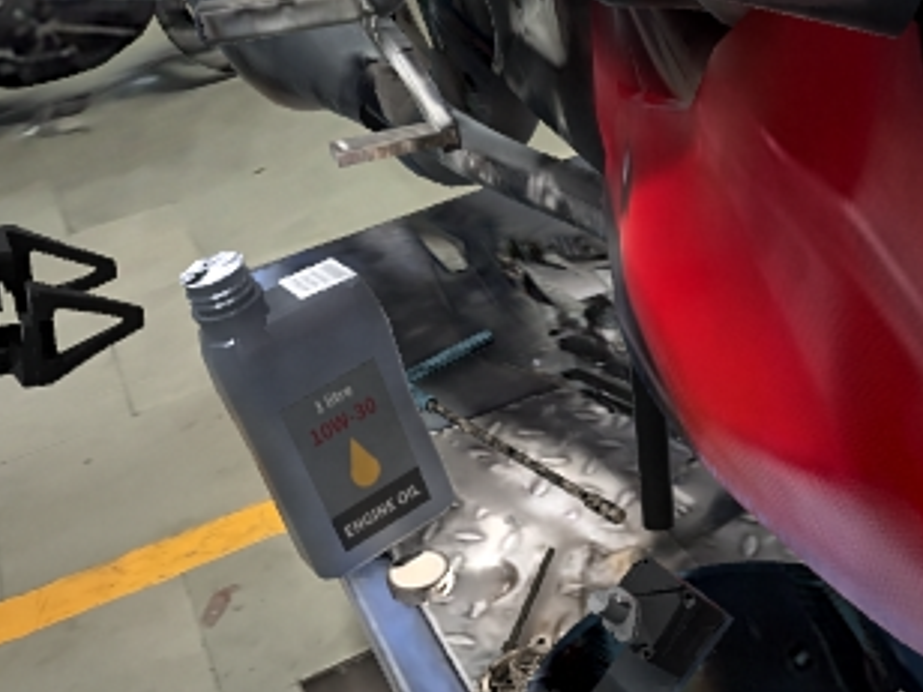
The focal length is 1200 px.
Can you measure the grey oil bottle at (325, 408) to the round disc at (430, 576)?
=> approx. 129 millimetres
Please work out how wide the grey oil bottle at (325, 408) is.
=> approx. 112 millimetres
